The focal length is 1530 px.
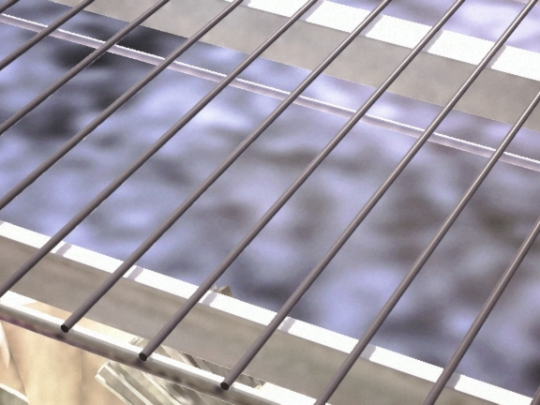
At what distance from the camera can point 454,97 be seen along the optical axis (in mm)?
538

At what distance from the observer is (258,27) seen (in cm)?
60.3

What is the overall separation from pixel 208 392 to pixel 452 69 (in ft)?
0.679

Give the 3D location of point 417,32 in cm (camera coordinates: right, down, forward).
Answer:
(5.7, -6.5, 58.7)

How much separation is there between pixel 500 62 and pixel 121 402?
10.59 inches

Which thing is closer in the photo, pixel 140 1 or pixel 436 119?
pixel 436 119

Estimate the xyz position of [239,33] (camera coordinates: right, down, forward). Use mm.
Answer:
(-12, -68, 609)

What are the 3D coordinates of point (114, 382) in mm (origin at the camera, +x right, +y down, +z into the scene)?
(-57, 66, 564)

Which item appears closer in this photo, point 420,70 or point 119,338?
point 420,70

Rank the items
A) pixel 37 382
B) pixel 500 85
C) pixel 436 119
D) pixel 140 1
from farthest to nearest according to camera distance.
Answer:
pixel 37 382 > pixel 140 1 > pixel 500 85 > pixel 436 119

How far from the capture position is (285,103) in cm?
53.1

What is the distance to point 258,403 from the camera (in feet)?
1.337

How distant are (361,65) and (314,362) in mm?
184

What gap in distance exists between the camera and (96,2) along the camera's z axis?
634 mm

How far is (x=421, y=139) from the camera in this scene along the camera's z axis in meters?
0.514

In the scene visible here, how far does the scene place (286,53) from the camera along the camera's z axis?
0.603 metres

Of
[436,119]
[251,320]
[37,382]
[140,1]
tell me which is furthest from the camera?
[37,382]

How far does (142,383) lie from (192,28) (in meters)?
0.153

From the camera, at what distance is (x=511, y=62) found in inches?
22.42

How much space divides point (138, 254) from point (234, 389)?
0.210ft

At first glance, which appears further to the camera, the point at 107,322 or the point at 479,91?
the point at 479,91

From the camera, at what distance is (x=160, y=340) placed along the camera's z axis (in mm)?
423

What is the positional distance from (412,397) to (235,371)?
2.03 inches
